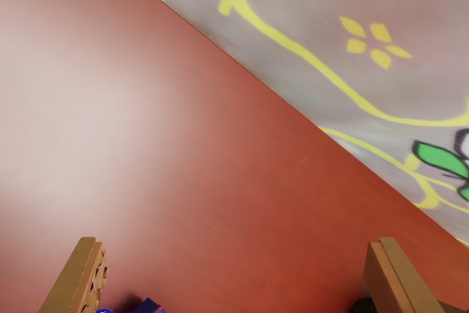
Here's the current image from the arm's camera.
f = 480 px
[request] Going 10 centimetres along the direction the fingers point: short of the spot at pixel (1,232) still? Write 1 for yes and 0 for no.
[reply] 1
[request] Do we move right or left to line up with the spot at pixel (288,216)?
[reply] Right.
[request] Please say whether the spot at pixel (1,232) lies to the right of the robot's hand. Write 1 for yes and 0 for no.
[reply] 0
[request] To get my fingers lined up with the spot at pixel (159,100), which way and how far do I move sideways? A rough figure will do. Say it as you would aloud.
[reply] Five centimetres to the left.
